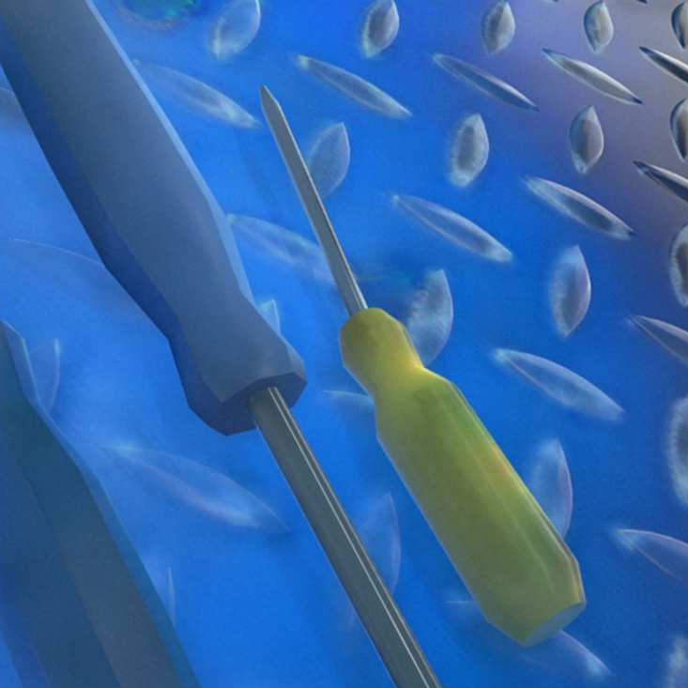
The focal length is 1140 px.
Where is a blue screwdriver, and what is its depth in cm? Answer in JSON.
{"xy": [60, 40], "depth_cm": 20.9}
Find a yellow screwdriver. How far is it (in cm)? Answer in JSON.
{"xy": [512, 588], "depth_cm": 18.0}
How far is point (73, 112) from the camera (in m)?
0.203
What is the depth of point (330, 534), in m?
0.175
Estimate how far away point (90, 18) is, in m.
0.216
